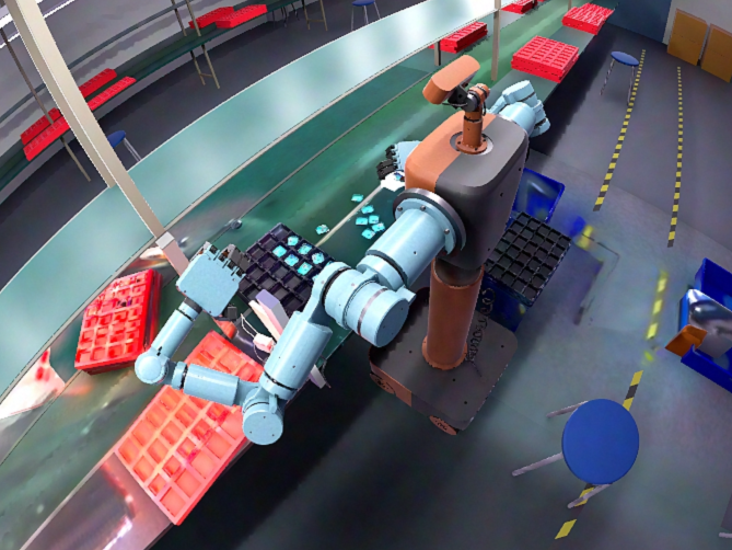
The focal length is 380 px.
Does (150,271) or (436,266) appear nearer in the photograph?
(436,266)

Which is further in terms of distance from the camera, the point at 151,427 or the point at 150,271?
the point at 150,271

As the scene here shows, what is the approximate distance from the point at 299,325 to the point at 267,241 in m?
0.775

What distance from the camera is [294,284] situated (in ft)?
3.996

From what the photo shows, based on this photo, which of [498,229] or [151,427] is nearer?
[498,229]

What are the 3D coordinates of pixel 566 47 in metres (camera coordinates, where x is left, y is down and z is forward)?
(-1.410, -1.558, 2.038)

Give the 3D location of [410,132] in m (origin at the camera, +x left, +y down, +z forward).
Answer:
(-0.215, -0.674, 1.693)

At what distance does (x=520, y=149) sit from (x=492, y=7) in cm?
151.8

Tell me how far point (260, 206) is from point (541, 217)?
1713 millimetres

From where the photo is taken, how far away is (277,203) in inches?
59.14

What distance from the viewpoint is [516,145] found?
714 mm

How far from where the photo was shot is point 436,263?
104.7 cm

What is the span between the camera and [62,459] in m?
0.914

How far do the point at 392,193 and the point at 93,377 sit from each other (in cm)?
135.3

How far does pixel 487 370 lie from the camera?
1.466m

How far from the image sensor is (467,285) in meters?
1.042

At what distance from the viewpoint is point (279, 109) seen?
108.4 centimetres

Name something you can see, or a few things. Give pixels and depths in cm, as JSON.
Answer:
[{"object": "shiny silver container", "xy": [712, 319], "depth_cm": 144.0}, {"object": "stool", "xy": [596, 453], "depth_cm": 103.9}]
